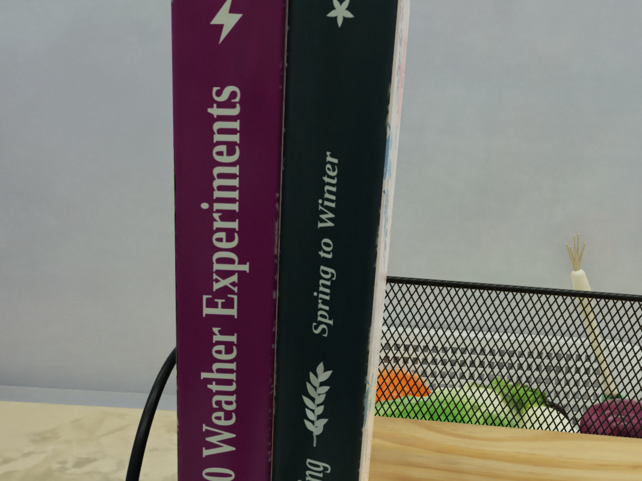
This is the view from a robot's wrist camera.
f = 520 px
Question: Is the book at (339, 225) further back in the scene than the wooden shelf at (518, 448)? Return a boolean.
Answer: False

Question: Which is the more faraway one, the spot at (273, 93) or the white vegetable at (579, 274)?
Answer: The white vegetable at (579, 274)

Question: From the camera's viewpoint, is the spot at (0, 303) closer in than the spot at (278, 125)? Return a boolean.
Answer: False

